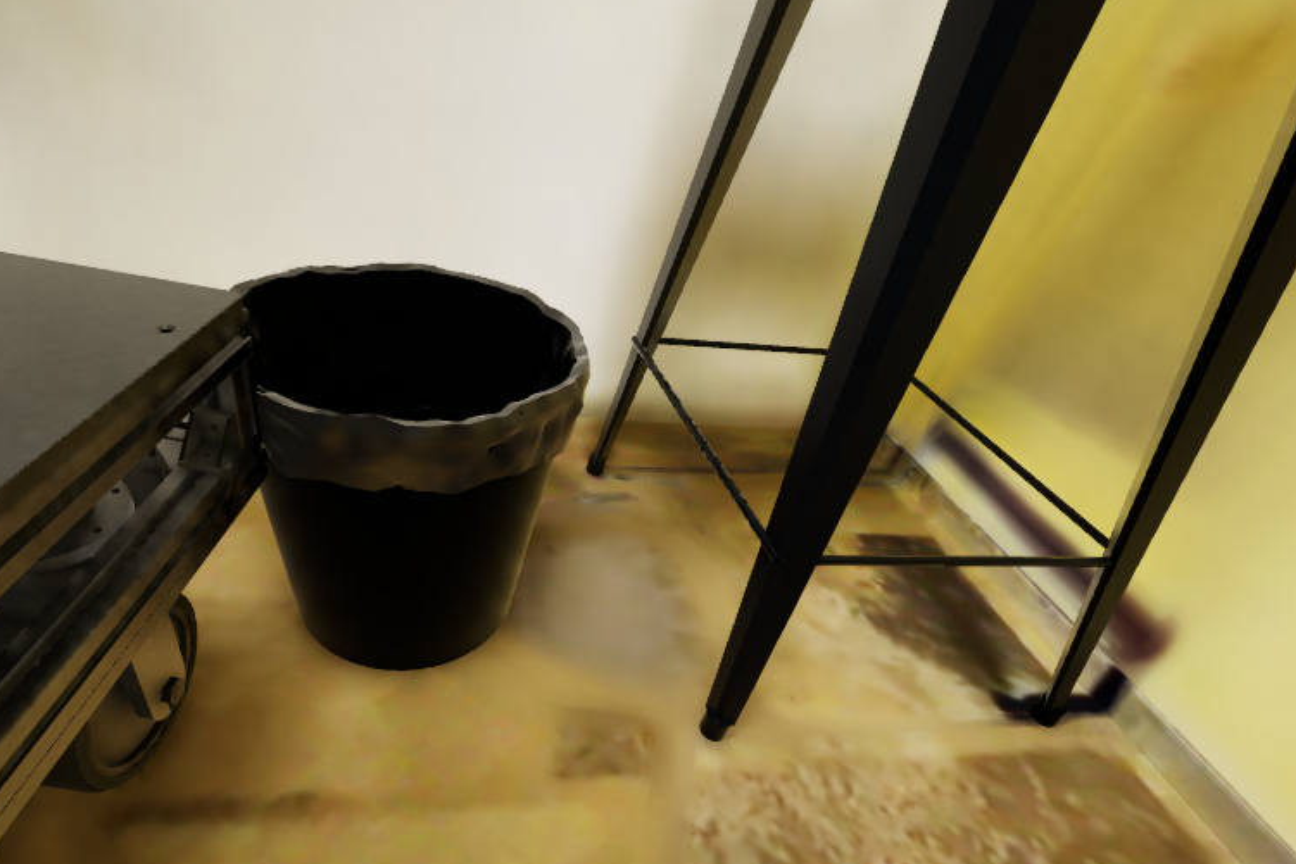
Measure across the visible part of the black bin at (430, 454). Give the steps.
Real size ≈ 39.0 cm
Edge pixels: (400, 263), (459, 658)
Size in the image = √((459 − 400)² + (658 − 263)²) = 399 px
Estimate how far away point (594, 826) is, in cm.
54.5
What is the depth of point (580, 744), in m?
0.603
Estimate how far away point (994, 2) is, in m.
0.338
